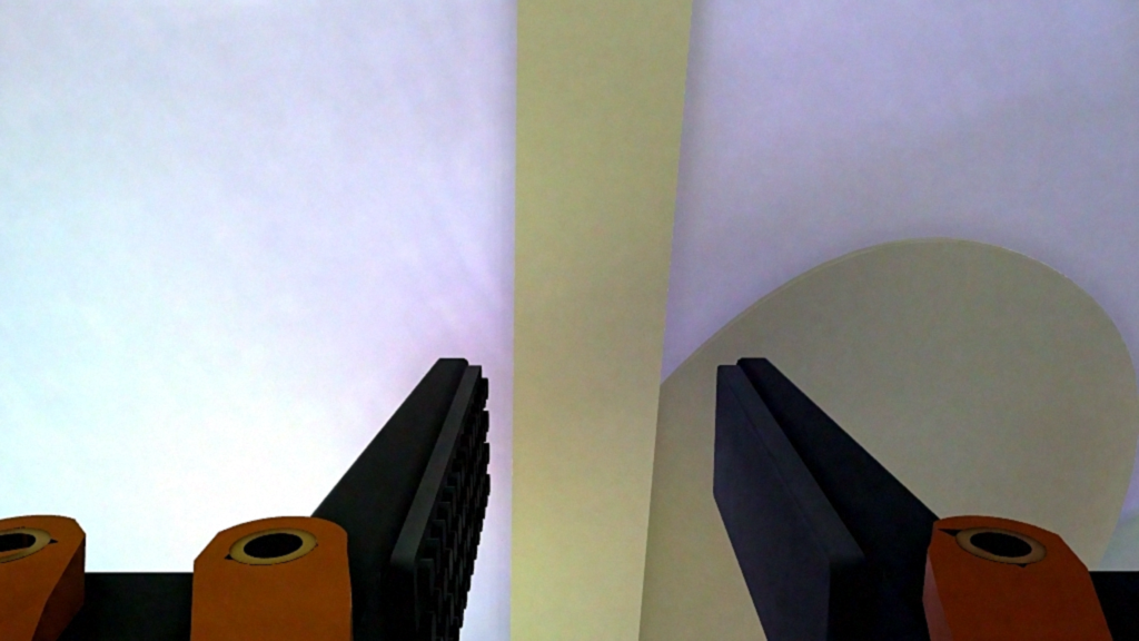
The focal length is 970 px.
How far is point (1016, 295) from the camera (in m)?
0.159
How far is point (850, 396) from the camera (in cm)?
16.8
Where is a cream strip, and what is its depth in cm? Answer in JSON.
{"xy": [621, 242], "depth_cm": 15.3}
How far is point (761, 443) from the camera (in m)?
0.107
